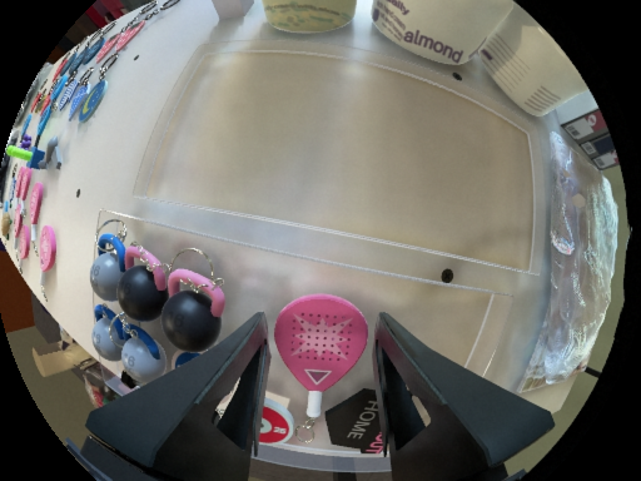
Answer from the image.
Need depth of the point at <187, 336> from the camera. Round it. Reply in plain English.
About 8 cm from the camera.
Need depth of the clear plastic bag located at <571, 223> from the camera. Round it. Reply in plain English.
About 10 cm from the camera.
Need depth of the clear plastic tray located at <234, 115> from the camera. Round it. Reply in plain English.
About 11 cm from the camera.
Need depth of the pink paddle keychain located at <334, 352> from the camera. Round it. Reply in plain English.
About 10 cm from the camera.
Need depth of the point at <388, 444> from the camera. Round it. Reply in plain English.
About 6 cm from the camera.
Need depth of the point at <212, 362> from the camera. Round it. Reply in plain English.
About 5 cm from the camera.
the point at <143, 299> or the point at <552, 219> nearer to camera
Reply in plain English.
The point at <143, 299> is closer to the camera.
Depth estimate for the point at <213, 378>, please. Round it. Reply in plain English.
Roughly 4 cm from the viewpoint.
